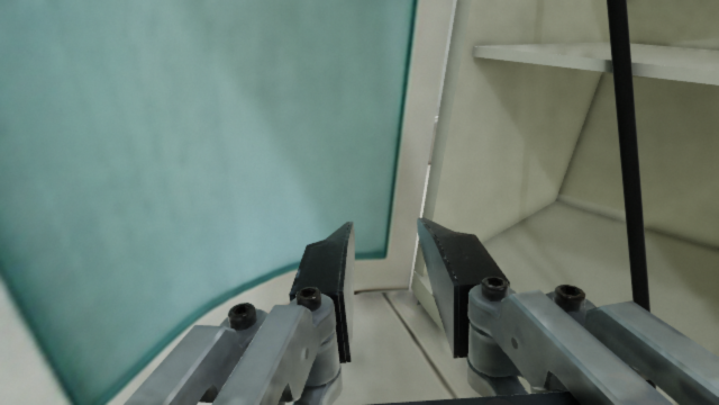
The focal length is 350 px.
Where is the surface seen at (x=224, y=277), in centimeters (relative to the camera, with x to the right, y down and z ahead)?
(-12.2, 6.8, 31.9)

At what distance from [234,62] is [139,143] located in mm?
85

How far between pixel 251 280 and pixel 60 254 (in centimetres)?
16.8

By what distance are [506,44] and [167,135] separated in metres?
0.29

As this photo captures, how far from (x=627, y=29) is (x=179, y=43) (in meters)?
0.29

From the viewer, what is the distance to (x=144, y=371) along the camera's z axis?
269 mm

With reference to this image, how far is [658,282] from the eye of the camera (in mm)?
417

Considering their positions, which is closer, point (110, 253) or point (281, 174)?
point (110, 253)

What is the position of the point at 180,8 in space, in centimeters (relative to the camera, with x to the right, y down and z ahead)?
(-11.1, -12.0, 21.8)

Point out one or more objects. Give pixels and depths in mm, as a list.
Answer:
- black rod (637, 278): 272 mm

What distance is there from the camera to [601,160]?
531mm

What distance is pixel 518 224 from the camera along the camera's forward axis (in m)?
0.52

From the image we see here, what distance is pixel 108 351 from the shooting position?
23.6 centimetres

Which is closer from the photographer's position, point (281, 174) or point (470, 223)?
point (281, 174)

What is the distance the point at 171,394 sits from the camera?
46mm

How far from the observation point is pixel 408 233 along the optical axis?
38.3cm

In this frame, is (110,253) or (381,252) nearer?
(110,253)

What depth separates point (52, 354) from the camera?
0.662 ft
